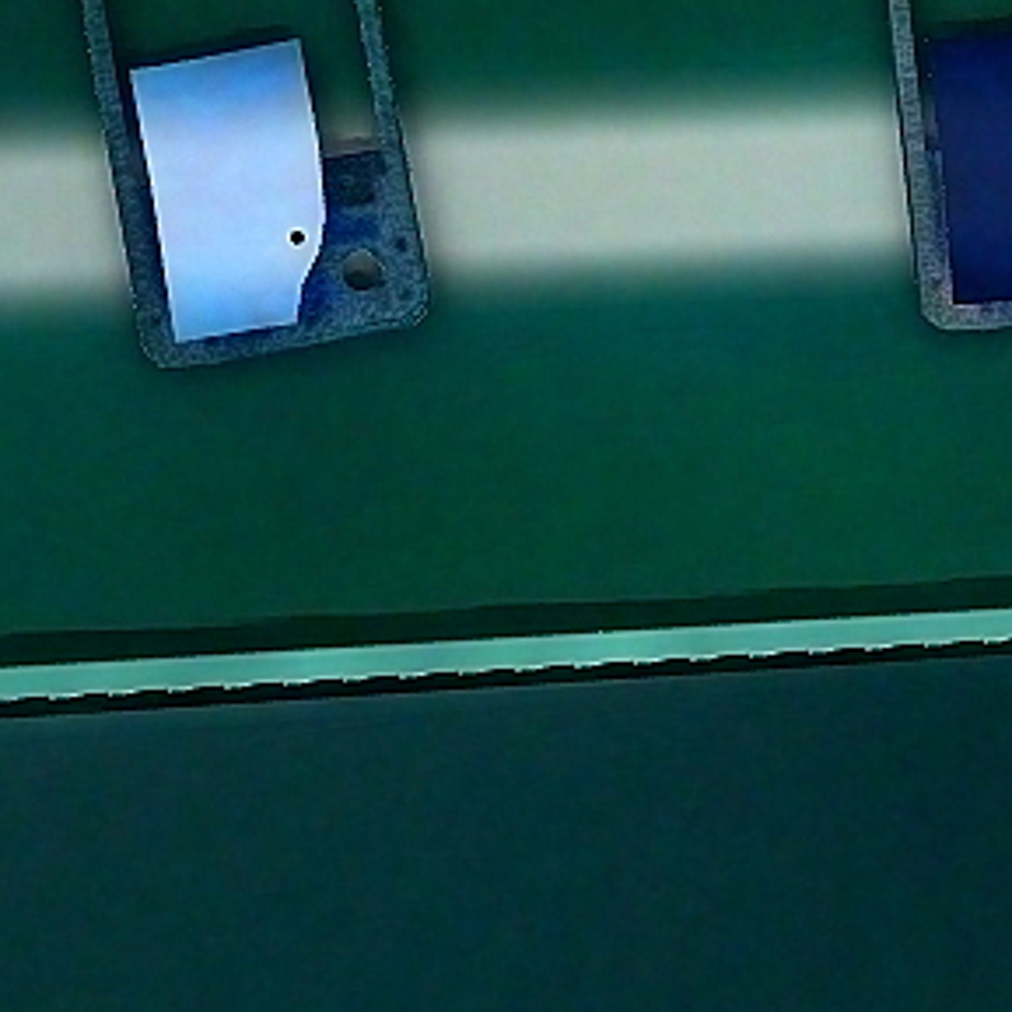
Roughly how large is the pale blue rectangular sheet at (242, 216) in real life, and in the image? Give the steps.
True size ≈ 7.4 cm
Opposite edges: (215, 56), (261, 328)
Size in pixels = √((261 - 215)² + (328 - 56)²) = 276 px
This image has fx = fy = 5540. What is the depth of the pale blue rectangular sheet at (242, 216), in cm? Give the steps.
Distance from the camera = focal length · true size / size in pixels = 5540 · 7.4 / 276 = 148.5 cm
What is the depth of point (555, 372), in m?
1.50
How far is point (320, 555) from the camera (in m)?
1.48
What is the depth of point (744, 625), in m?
1.48
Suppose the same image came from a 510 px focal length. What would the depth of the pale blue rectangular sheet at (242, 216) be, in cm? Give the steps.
Distance from the camera = focal length · true size / size in pixels = 510 · 7.4 / 276 = 13.7 cm
